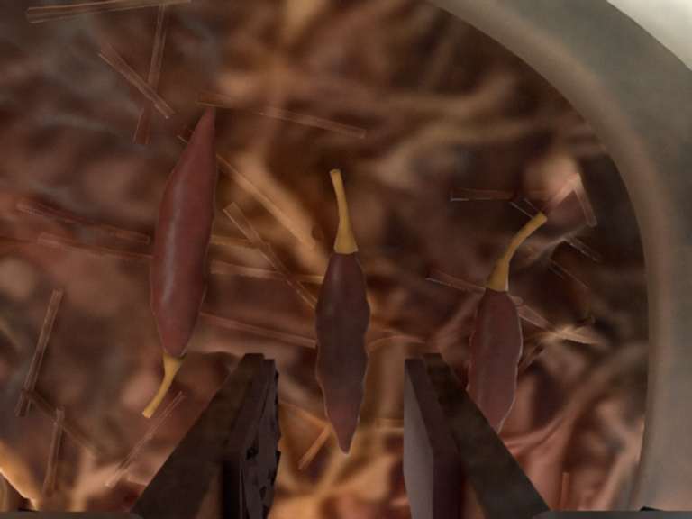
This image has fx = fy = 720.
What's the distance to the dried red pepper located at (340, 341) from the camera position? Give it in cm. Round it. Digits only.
13
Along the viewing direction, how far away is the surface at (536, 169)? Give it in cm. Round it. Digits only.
13
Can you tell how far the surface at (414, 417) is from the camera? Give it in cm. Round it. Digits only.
11
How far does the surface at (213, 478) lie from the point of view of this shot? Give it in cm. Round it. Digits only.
8
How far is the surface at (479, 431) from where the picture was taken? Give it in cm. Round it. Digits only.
9
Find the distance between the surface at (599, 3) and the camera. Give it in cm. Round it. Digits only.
9
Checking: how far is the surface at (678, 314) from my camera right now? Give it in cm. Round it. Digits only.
15
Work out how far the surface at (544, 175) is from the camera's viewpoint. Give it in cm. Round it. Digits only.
13
